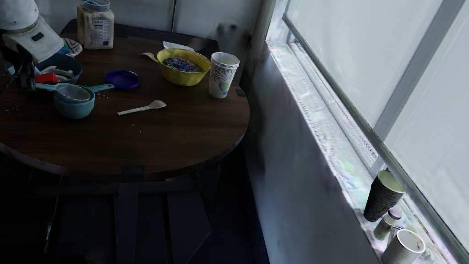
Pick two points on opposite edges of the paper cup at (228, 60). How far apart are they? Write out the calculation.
Real size ≈ 8.7 cm
Opposite edges: (211, 56), (239, 63)
Size in pixels = √((239 − 211)² + (63 − 56)²) = 29 px
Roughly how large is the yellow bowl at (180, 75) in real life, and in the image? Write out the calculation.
Real size ≈ 15.1 cm
Opposite edges: (159, 63), (207, 71)
Size in pixels = √((207 − 159)² + (71 − 63)²) = 49 px
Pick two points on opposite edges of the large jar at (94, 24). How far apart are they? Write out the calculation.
Real size ≈ 12.4 cm
Opposite edges: (77, 24), (114, 24)
Size in pixels = 114 − 77 = 37 px
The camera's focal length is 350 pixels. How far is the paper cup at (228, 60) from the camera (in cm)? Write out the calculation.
Distance from the camera = focal length × real size ÷ size in pixels = 350 × 8.7 ÷ 29 = 105.0 cm
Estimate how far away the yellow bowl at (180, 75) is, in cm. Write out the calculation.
Distance from the camera = focal length × real size ÷ size in pixels = 350 × 15.1 ÷ 49 = 107.9 cm
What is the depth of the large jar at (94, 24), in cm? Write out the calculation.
Distance from the camera = focal length × real size ÷ size in pixels = 350 × 12.4 ÷ 37 = 117.3 cm
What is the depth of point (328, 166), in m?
1.277
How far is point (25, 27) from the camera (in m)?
0.601
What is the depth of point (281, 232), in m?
1.629
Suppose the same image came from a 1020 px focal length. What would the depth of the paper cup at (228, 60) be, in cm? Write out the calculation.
Distance from the camera = focal length × real size ÷ size in pixels = 1020 × 8.7 ÷ 29 = 306.0 cm
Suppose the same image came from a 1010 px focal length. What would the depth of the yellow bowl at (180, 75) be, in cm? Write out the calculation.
Distance from the camera = focal length × real size ÷ size in pixels = 1010 × 15.1 ÷ 49 = 311.2 cm
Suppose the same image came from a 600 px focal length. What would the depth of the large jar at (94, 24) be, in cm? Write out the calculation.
Distance from the camera = focal length × real size ÷ size in pixels = 600 × 12.4 ÷ 37 = 201.1 cm
